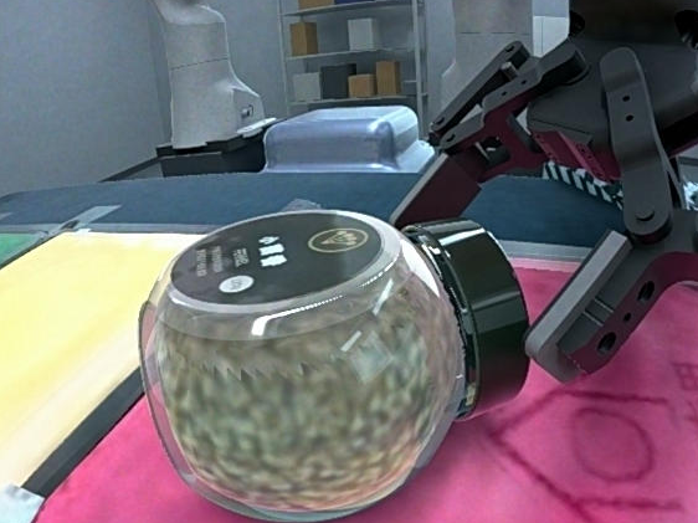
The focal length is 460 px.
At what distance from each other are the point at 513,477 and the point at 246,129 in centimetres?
76.2

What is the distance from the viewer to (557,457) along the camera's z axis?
12.9 centimetres

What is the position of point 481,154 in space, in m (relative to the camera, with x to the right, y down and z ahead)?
(0.054, -0.045, 0.182)

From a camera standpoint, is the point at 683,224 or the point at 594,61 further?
the point at 594,61

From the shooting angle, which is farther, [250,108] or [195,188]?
[250,108]

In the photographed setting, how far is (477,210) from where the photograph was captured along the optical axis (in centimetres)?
35.3

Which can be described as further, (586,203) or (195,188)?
(195,188)

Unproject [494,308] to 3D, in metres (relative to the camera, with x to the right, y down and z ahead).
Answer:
(0.038, 0.012, 0.115)

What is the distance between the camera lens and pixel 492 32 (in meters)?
0.529

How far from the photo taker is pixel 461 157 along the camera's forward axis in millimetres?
178

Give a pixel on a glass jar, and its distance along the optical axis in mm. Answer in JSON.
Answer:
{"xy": [275, 426], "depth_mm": 87}

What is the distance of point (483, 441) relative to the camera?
141 mm

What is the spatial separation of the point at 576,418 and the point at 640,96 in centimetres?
11.0

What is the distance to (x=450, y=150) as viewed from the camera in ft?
0.587

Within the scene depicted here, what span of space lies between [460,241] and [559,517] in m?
0.086

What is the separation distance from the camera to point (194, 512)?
124 millimetres

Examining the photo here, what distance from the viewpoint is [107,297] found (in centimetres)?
26.9

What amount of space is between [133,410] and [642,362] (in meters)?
0.215
